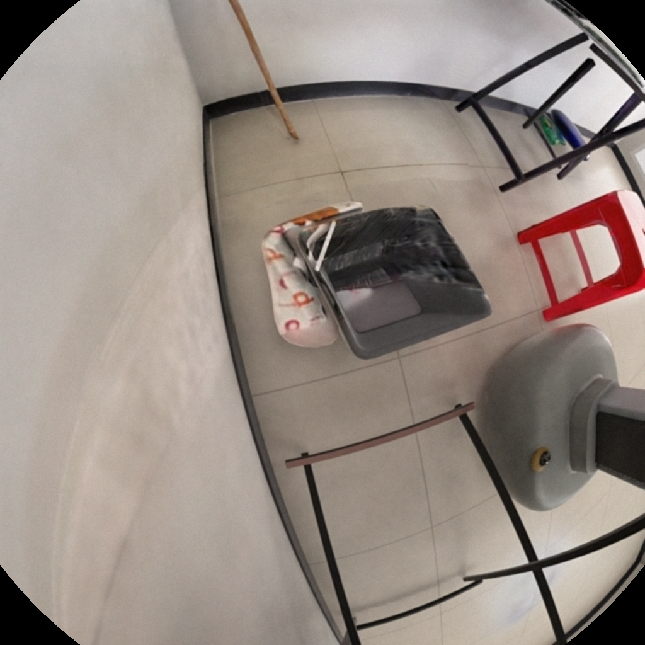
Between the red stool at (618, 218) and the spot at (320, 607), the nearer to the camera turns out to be the red stool at (618, 218).
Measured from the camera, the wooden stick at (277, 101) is 651 millimetres away.
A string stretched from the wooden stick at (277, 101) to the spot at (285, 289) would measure 622 millimetres.
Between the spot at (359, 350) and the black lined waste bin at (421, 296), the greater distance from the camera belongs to the black lined waste bin at (421, 296).
